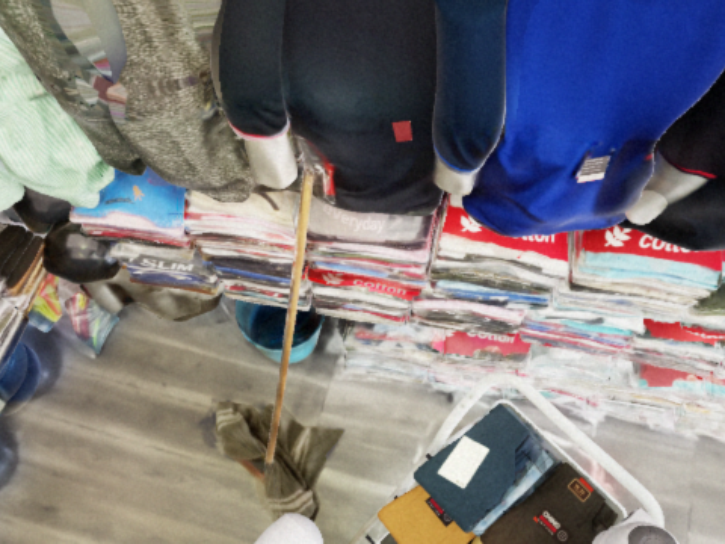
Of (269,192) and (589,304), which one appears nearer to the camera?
(269,192)

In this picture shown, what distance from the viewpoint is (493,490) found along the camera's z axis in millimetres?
1635

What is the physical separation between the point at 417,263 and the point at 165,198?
63.6 cm

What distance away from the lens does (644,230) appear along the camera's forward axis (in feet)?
4.997

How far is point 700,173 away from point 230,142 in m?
0.855

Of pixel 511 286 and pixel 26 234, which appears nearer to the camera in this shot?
pixel 511 286

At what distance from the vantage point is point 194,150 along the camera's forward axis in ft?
4.464

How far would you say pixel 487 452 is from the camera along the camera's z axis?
5.485 ft

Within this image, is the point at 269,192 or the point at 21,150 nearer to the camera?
the point at 21,150

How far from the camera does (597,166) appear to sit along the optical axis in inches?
46.92

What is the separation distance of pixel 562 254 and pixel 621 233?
131 millimetres

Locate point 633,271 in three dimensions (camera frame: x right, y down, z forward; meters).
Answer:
(0.584, -0.002, 1.572)

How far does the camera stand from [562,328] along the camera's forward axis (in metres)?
1.909

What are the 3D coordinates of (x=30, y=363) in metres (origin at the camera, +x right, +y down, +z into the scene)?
(-1.189, 0.328, 2.498)

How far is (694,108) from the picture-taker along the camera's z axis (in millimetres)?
1127

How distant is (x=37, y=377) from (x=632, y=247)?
2057mm

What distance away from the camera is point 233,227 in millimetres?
1680
